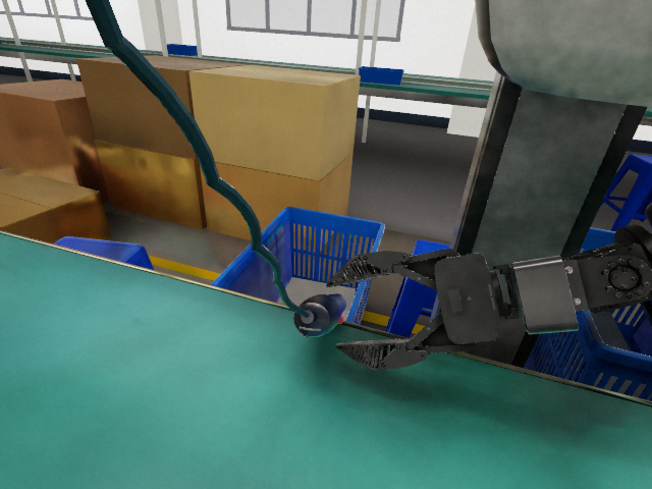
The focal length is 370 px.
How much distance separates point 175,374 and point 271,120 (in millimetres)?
1470

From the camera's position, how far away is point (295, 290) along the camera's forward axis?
147.8cm

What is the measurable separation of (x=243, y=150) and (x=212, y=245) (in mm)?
545

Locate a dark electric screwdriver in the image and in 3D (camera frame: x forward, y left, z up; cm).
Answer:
(325, 317), at (35.0, 0.0, -7.0)

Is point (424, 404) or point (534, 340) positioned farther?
point (534, 340)

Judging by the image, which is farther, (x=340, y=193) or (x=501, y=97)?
(x=340, y=193)

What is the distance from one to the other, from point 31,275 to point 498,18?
2.144 feet

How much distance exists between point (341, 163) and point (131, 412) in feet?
5.885

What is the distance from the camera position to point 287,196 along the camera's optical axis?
183.7cm

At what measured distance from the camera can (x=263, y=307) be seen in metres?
0.510

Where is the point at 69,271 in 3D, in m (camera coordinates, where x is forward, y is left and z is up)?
(0.555, 0.388, -0.041)

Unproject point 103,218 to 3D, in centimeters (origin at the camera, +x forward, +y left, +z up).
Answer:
(187.0, 113.5, 13.2)

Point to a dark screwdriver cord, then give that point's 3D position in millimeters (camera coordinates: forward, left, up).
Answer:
[126,48], at (95, 51, 51)

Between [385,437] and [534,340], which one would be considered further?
[534,340]

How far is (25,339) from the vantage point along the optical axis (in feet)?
1.426

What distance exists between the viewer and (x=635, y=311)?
1698 mm

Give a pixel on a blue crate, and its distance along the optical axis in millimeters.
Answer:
(272,238), 1395 millimeters

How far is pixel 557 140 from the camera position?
414mm

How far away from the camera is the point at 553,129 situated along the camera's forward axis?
0.410m

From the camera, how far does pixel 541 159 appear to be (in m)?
0.428
